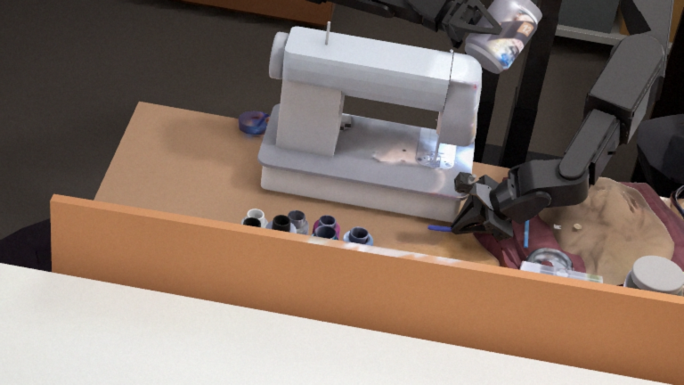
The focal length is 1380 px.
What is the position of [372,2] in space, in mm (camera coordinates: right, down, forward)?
(56, -344, 2494)

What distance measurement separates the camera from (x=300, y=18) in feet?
13.749

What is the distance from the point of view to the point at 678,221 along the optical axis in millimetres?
2439

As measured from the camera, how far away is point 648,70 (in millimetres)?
2323

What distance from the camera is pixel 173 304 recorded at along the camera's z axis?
2.117m

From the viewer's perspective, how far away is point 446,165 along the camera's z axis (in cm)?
243.6

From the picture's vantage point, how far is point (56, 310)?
6.817 feet

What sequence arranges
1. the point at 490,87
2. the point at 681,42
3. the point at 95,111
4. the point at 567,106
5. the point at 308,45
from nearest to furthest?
the point at 308,45
the point at 490,87
the point at 681,42
the point at 95,111
the point at 567,106

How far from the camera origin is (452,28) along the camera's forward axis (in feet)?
7.865

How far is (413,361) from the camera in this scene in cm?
208.0

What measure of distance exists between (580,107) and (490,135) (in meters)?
0.342

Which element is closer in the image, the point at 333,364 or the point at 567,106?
the point at 333,364

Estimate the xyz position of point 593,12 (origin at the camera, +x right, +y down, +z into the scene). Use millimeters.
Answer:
(762, -547, 4180)

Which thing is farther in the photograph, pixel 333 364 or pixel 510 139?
pixel 510 139

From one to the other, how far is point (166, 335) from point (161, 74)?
6.571ft

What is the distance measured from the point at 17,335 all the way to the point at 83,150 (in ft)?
5.482

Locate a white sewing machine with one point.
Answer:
(410, 159)

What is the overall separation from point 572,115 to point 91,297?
2.241 meters
